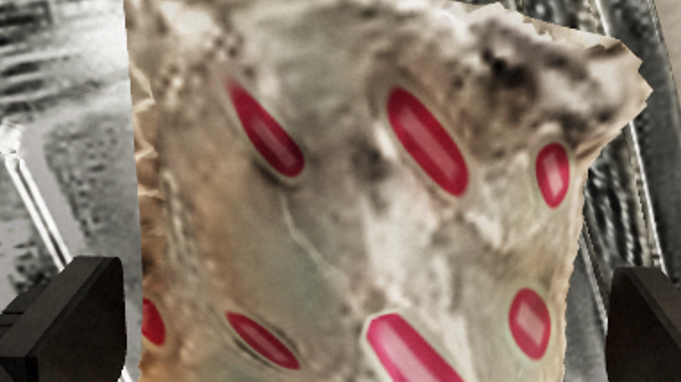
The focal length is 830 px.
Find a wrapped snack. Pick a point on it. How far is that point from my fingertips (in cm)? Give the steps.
Where the fingertips would meet: pixel (368, 297), depth ≈ 15.2 cm
Wrapped snack: pixel (327, 288), depth ≈ 14.3 cm
Ahead = object depth - fingertip depth = 14.3 - 15.2 = -0.9 cm
Right of the fingertips ≈ -0.7 cm
Down from the fingertips ≈ -0.3 cm
Total distance = √(ahead² + right² + down²) = √((-0.9)² + (-0.7)² + (-0.3)²) = 1.2 cm
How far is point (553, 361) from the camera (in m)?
0.176
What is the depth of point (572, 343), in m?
0.204
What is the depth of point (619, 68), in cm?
14.4
